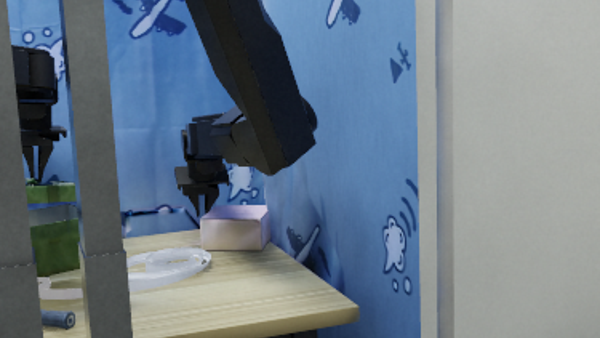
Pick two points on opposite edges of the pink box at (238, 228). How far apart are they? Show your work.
Actual span ≈ 14.0 cm
Edges: (200, 228), (270, 228)
Apparent span = 270 - 200 = 70 px
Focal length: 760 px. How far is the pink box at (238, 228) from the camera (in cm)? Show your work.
Depth = focal length · actual span / apparent span = 760 · 14.0 / 70 = 152.0 cm
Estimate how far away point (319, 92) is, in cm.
127.7
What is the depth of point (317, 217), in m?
1.352
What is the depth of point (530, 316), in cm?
232.9
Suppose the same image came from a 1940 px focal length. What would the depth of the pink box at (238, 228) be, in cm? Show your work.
Depth = focal length · actual span / apparent span = 1940 · 14.0 / 70 = 388.0 cm
